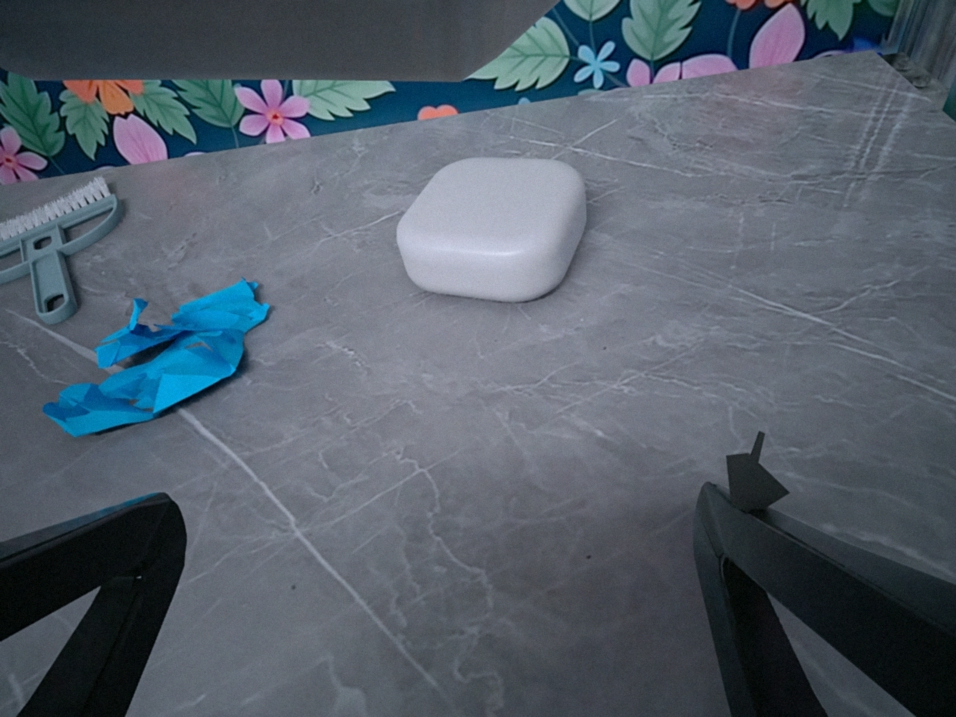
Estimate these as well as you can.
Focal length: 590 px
The Euclidean distance from the gripper fingertips to the grey brush near (43, 282) is 36.2 cm.
In the wrist camera view, aligning the jaws with the point at (863, 546) takes a move of 12.4 cm right and 4.8 cm down.
To face the point at (868, 246) head-on, the hand should translate 18.4 cm right and 1.8 cm up.
The side offset from the fingertips to the blue paper scrap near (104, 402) works out to 15.8 cm left.
The gap from the gripper tips to the point at (332, 313) is around 20.5 cm.
